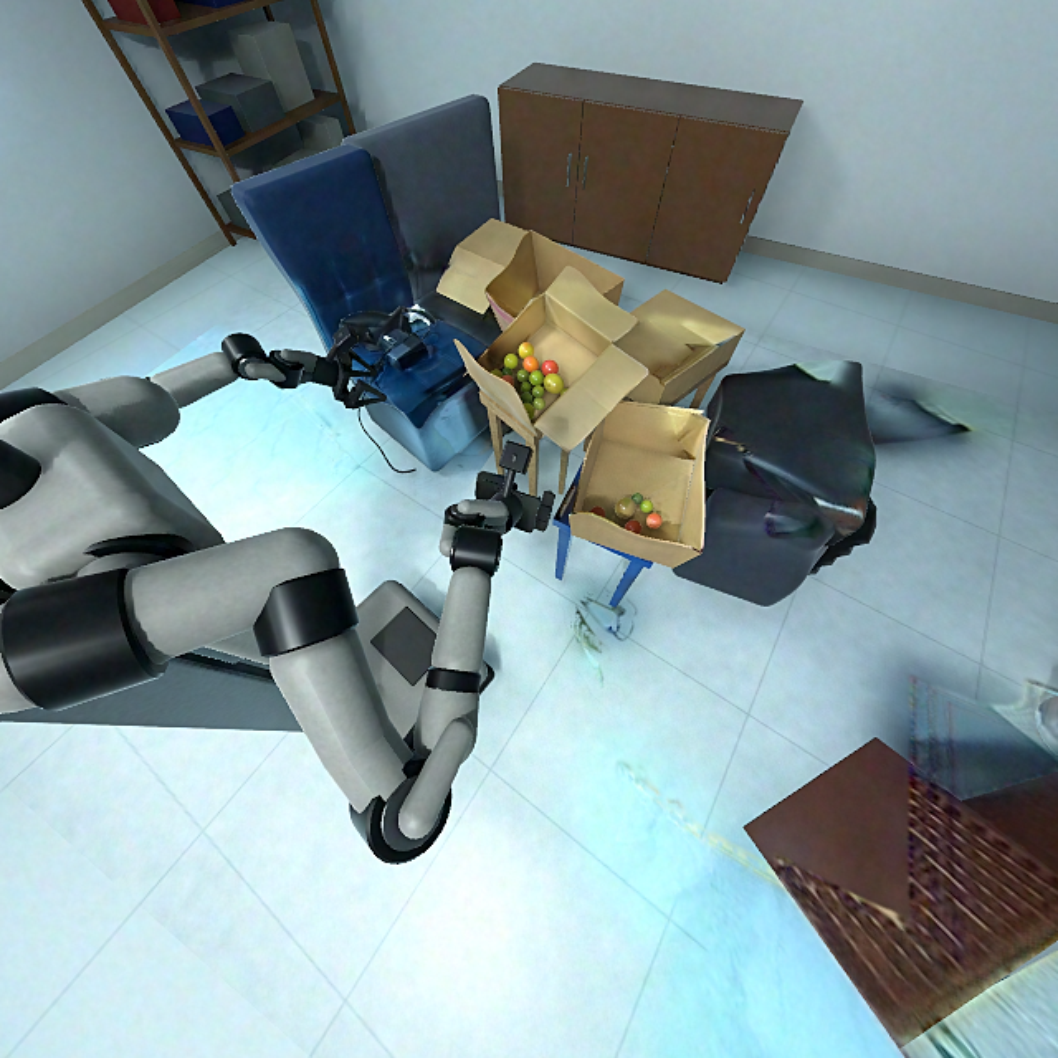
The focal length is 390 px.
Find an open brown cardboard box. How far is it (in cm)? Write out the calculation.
Location: (566, 314)
Opposite edges: (502, 406), (606, 299)
Size in the image = √((606 − 502)² + (406 − 299)²) = 149 px
Physical size ≈ 43.1 cm
Distance = focal length × physical size ÷ size in the image = 390 × 43.1 ÷ 149 = 112.8 cm
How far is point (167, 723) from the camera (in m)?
0.552
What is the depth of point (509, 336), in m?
1.173
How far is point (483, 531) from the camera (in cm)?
50.7
